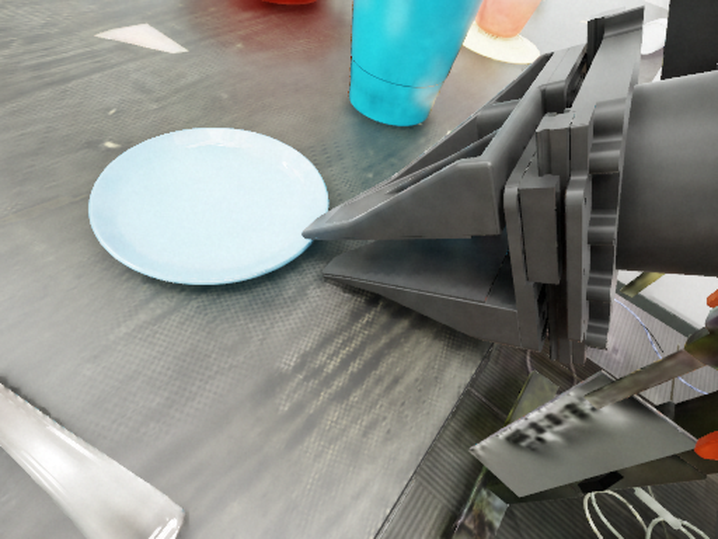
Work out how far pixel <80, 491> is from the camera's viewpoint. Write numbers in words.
Ninety-eight millimetres
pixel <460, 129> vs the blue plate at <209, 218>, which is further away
The blue plate at <209, 218>
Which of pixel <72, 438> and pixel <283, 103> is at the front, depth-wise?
Pixel <72, 438>
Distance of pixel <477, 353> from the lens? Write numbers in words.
One hundred forty-seven millimetres
